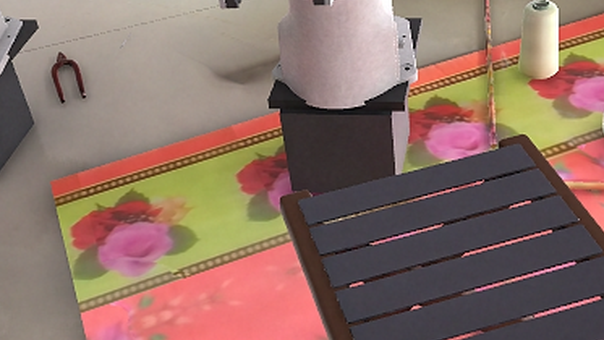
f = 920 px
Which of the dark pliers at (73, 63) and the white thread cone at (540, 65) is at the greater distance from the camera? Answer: Of the dark pliers at (73, 63) and the white thread cone at (540, 65), the more distant from the viewpoint is the dark pliers.
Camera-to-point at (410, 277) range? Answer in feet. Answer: The camera depth at the point at (410, 277) is 2.4 feet.
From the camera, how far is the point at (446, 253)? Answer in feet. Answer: The point at (446, 253) appears at a camera distance of 2.5 feet.
